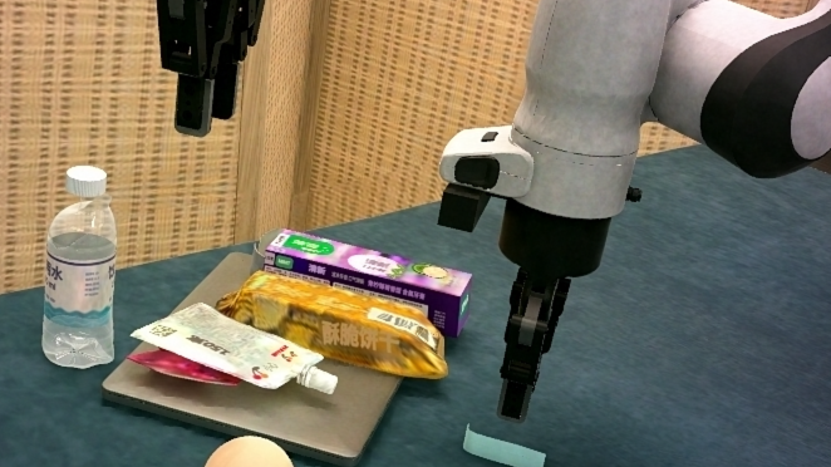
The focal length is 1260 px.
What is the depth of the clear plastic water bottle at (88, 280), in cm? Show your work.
Actual size ≈ 5.3 cm
Endpoints: (45, 280), (114, 281)
Size in the image = √((114 - 45)² + (281 - 280)²) = 69 px
Depth = focal length · actual size / size in the image = 1260 · 5.3 / 69 = 96.8 cm
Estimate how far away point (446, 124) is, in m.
2.262
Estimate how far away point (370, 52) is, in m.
2.320
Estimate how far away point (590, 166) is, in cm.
84.2
